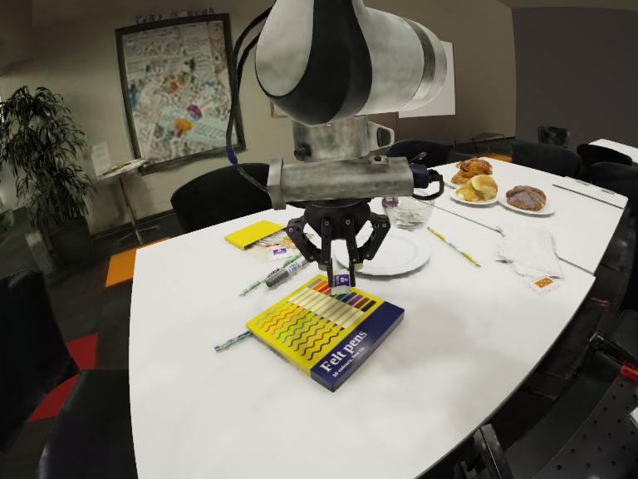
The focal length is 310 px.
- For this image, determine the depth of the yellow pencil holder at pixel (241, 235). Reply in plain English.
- The scene depth at the yellow pencil holder at pixel (241, 235) is 27.6 inches.
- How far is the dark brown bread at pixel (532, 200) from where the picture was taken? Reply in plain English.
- Seen from the camera, the dark brown bread at pixel (532, 200) lies at a depth of 27.3 inches.
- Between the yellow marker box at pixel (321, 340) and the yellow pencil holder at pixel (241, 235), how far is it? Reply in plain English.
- The distance of the yellow pencil holder at pixel (241, 235) from the yellow marker box at pixel (321, 340) is about 15.9 inches.
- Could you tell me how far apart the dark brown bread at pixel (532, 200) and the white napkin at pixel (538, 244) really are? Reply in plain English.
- The distance of the dark brown bread at pixel (532, 200) from the white napkin at pixel (538, 244) is about 8.9 inches.
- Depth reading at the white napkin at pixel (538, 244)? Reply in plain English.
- In camera coordinates, the white napkin at pixel (538, 244) has a depth of 21.1 inches.
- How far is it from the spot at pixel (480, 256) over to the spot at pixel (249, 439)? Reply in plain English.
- The estimated distance from the spot at pixel (249, 439) to the spot at pixel (480, 256) is 19.9 inches.
